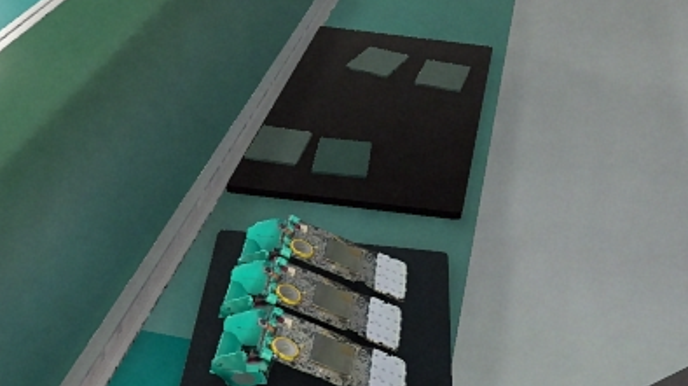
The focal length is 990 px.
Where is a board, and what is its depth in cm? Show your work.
Pixel: (332, 308)
Edges: (230, 284), (401, 315)
Apparent size = √((401 − 230)² + (315 − 284)²) = 174 px
True size ≈ 17.4 cm
Depth = focal length × true size ÷ apparent size = 990 × 17.4 ÷ 174 = 99.0 cm
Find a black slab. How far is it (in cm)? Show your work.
Pixel: (409, 151)
Edges: (270, 108), (476, 133)
Apparent size = √((476 − 270)² + (133 − 108)²) = 208 px
True size ≈ 28.3 cm
Depth = focal length × true size ÷ apparent size = 990 × 28.3 ÷ 208 = 134.7 cm
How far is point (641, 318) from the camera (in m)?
2.19
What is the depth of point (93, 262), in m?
1.08
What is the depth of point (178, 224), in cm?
114.0
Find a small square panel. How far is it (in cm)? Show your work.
Pixel: (334, 159)
Edges: (316, 155), (368, 160)
Apparent size = √((368 − 316)² + (160 − 155)²) = 52 px
True size ≈ 6.6 cm
Depth = focal length × true size ÷ apparent size = 990 × 6.6 ÷ 52 = 125.7 cm
